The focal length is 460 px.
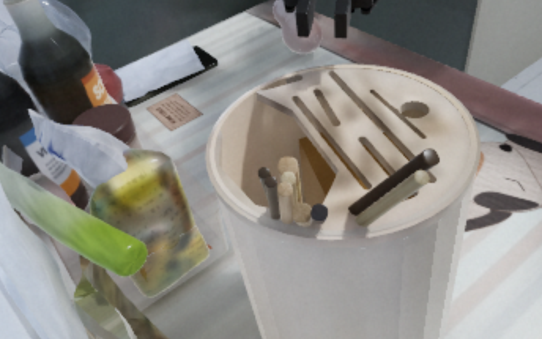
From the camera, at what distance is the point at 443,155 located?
239 millimetres

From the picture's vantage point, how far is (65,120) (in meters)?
0.465

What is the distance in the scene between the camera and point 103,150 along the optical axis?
32.4 centimetres

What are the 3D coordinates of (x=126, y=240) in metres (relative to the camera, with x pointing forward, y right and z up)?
(0.303, -0.096, -0.047)

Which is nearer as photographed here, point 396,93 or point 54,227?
point 396,93

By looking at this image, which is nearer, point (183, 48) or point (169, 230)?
point (169, 230)

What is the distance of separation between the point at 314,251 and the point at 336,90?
0.120 metres

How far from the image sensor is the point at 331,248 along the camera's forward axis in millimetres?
213

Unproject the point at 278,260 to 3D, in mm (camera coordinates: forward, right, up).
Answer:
(236, 4, -48)

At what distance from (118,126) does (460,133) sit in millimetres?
299

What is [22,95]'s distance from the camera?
43.8 cm

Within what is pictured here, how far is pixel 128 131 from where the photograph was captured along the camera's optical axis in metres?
0.433

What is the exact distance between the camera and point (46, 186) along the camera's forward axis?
394 mm

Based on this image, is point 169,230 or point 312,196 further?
point 169,230

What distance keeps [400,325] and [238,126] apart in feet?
0.522

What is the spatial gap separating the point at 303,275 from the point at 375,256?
0.040 m

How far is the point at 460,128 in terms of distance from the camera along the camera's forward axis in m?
0.253
